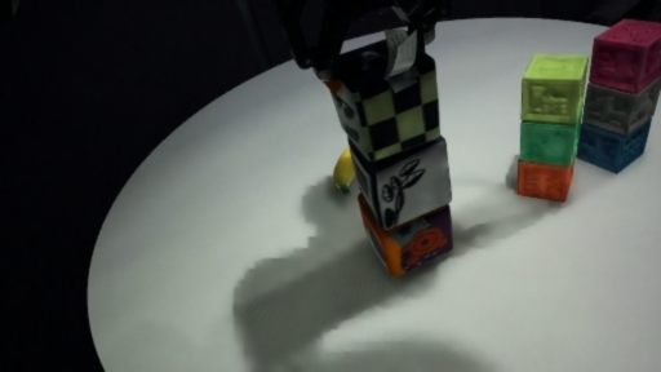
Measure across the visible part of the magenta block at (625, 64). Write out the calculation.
Physical size ≈ 8.0 cm
Opposite edges: (623, 90), (631, 19)
Size in the image = √((631 - 623)² + (90 - 19)²) = 71 px
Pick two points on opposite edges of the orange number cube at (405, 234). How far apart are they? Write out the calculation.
Physical size ≈ 9.6 cm
Opposite edges: (366, 234), (453, 234)
Size in the image = 453 - 366 = 87 px
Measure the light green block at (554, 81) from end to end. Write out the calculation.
Physical size ≈ 7.3 cm
Opposite edges: (553, 122), (555, 54)
Size in the image = √((555 - 553)² + (122 - 54)²) = 68 px
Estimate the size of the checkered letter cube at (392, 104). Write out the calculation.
Physical size ≈ 9.9 cm
Opposite edges: (368, 45), (410, 147)
Size in the image = √((410 - 368)² + (147 - 45)²) = 110 px
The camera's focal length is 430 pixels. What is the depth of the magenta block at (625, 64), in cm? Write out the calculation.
Depth = focal length · physical size / size in the image = 430 · 8.0 / 71 = 48.5 cm
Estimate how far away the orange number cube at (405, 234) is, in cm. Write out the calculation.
Depth = focal length · physical size / size in the image = 430 · 9.6 / 87 = 47.4 cm
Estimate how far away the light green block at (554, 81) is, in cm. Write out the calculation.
Depth = focal length · physical size / size in the image = 430 · 7.3 / 68 = 46.2 cm
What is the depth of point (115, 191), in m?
1.113
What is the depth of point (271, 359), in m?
0.441
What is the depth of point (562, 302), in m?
0.412
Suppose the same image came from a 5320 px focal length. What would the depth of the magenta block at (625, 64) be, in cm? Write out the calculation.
Depth = focal length · physical size / size in the image = 5320 · 8.0 / 71 = 599.4 cm
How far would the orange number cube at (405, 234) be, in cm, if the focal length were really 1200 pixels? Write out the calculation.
Depth = focal length · physical size / size in the image = 1200 · 9.6 / 87 = 132.4 cm
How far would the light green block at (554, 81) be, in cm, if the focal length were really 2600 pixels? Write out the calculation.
Depth = focal length · physical size / size in the image = 2600 · 7.3 / 68 = 279.1 cm
